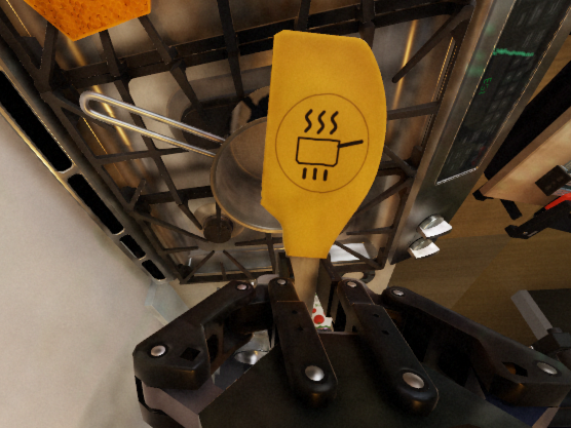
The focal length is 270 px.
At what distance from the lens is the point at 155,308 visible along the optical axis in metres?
0.647

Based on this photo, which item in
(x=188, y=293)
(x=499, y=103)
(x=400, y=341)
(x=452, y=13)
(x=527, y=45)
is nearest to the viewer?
(x=400, y=341)

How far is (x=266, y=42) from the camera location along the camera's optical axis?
1.156 feet

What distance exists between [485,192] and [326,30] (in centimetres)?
47.4

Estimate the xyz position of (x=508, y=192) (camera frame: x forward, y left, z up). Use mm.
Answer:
(617, -433, 34)

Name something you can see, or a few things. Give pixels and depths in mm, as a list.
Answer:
- range knob (436, 225): 591 mm
- yellow spatula (328, 113): 149 mm
- steel pot (235, 173): 420 mm

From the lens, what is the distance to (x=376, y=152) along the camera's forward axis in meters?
0.157

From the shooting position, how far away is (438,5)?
0.351m

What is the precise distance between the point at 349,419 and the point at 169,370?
1.93 inches

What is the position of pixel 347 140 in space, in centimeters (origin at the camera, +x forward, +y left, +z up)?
(15.1, -3.0, 3.6)

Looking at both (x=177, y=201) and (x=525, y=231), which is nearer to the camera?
(x=177, y=201)

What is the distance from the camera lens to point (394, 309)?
0.395ft

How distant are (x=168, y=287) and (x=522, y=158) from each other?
0.842 meters

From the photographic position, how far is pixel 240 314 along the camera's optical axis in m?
0.112

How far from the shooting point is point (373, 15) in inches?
12.78

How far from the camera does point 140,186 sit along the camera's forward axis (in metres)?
0.444

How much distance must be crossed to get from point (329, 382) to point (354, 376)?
0.050 feet

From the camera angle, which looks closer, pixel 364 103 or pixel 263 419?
pixel 263 419
